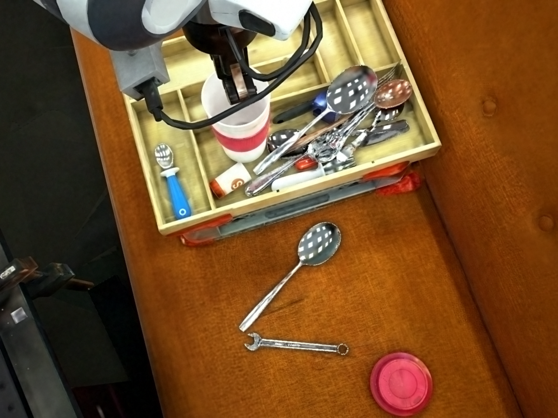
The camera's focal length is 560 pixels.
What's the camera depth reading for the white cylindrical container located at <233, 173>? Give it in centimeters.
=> 84.5 cm
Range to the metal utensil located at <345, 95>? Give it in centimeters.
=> 85.2 cm
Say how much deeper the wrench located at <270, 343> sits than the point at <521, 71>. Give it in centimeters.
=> 16.9 cm
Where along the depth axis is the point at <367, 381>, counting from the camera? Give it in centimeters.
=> 90.2 cm
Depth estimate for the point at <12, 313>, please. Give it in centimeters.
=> 64.9 cm
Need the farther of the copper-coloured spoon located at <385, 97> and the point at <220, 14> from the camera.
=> the copper-coloured spoon located at <385, 97>
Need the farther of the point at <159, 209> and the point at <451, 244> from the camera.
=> the point at <451, 244>
